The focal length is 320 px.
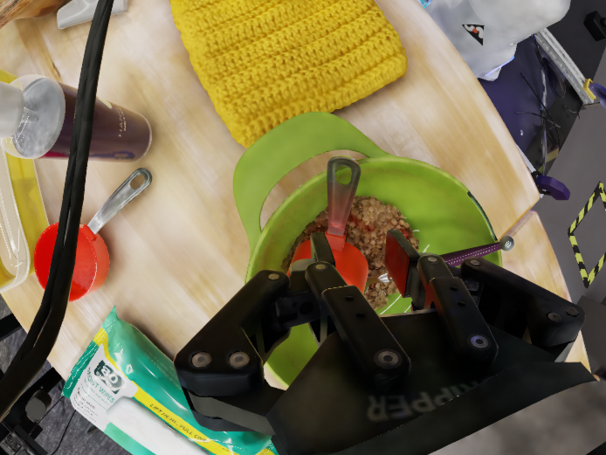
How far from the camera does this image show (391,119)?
269 mm

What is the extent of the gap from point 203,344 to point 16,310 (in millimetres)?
394

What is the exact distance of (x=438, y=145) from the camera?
27.5 cm

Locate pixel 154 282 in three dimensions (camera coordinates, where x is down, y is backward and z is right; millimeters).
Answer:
(53, -280, -142)

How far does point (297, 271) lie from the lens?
0.131 metres

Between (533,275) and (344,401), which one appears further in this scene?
(533,275)

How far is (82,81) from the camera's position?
0.318ft

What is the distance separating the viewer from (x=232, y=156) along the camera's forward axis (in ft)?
0.875

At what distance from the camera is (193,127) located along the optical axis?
0.260 metres

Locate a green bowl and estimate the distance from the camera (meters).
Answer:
[401, 181], 0.234 meters

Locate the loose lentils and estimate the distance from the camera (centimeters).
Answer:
(354, 224), 26.2 centimeters

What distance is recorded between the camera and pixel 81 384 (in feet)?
0.824

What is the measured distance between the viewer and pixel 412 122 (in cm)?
27.0

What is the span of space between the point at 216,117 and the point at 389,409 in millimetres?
260

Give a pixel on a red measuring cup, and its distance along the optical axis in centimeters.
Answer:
(90, 265), 26.3 centimeters

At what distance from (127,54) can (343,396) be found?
1.072ft

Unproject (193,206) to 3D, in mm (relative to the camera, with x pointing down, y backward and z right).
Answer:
(-19, -271, -98)

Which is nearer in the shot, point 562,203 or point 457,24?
point 457,24

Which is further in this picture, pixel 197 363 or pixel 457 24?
pixel 457 24

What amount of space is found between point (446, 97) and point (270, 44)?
0.172 m
